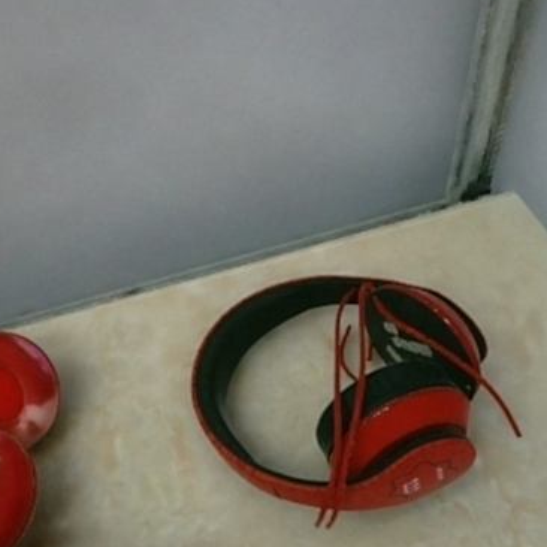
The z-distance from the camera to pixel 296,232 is 60.6 cm.
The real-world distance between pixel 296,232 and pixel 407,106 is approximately 15.4 cm.
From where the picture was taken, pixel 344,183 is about 57.5 cm away.
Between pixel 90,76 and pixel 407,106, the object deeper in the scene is pixel 407,106.
